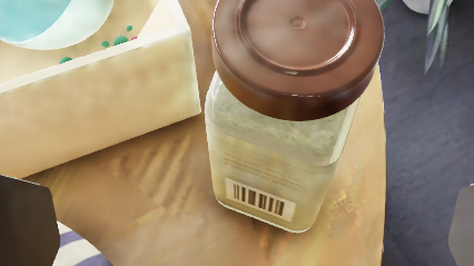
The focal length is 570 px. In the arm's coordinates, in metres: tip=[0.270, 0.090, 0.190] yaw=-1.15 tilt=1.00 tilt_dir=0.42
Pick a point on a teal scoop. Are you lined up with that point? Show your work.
Teal scoop: at (49, 10)
Where the gripper would land, going straight down: below the picture
Error right in the picture ~ -0.092 m
Error up in the picture ~ 0.138 m
Picture right, in the arm's axes = (cos(yaw), sin(yaw)) = (cos(-1.15), sin(-1.15)) = (0.408, -0.913)
Picture up, in the arm's axes = (-sin(yaw), cos(yaw)) = (0.913, 0.408)
Move = error right * picture right + error up * picture up = -0.092 * (0.408, -0.913) + 0.138 * (0.913, 0.408) = (0.088, 0.140) m
Target = tip + move = (0.270, 0.090) + (0.088, 0.140) = (0.358, 0.230) m
Length of the move = sqrt(0.088**2 + 0.140**2) = 0.165 m
Lined up (within 0.02 m)? 0.165 >= 0.02, so no
